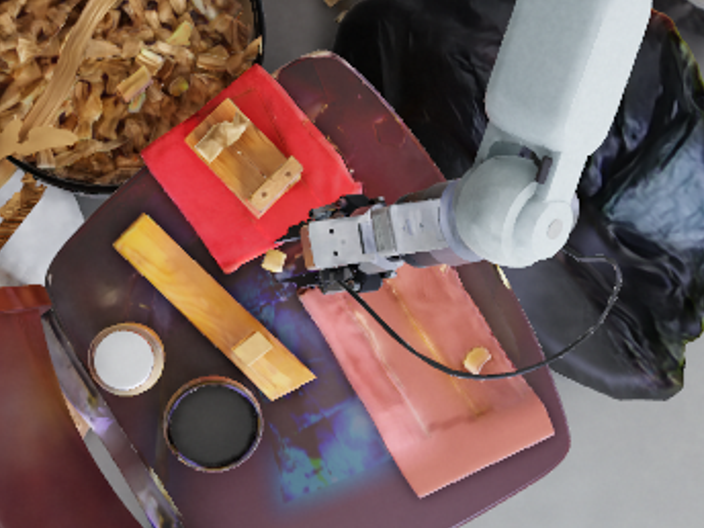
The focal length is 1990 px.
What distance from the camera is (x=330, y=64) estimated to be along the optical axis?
1984 millimetres

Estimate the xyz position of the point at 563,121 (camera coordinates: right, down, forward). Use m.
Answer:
(0.176, -0.118, 1.651)

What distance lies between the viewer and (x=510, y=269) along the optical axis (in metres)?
2.24

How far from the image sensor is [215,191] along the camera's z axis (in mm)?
1964

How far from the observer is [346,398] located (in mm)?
1974

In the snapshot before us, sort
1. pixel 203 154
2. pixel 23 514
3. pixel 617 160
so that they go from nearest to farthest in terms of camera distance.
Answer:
pixel 23 514 < pixel 203 154 < pixel 617 160

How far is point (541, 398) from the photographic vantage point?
1.99 metres

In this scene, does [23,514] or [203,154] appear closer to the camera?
[23,514]

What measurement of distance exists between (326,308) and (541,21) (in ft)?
1.41

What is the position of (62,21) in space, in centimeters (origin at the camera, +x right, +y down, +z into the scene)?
(-29.5, -24.7, 202.6)

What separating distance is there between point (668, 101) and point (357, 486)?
1.921ft

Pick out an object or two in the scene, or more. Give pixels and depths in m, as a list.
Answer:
- long wooden plank (256, 363): 1.953 m
- small wooden stand (273, 177): 1.890 m

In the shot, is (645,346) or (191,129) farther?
(645,346)

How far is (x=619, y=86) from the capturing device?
1679 millimetres

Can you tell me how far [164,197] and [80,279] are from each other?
0.12m

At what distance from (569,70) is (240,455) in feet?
1.73

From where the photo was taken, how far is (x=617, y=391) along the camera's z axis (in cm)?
227.5

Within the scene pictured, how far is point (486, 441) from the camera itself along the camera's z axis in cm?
197.8
